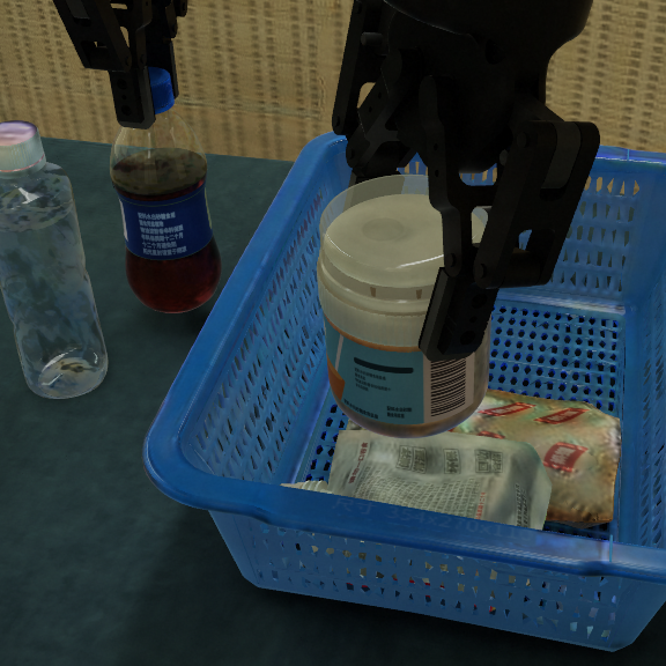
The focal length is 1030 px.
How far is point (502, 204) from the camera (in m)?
0.331
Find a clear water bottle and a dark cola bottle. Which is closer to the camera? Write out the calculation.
Clear water bottle: pixel (27, 263), depth ≈ 58.8 cm
Dark cola bottle: pixel (164, 261), depth ≈ 65.7 cm
Comparison: 58.8 < 65.7
Closer to the camera: clear water bottle
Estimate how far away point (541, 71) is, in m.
0.337
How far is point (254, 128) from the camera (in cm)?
152.2
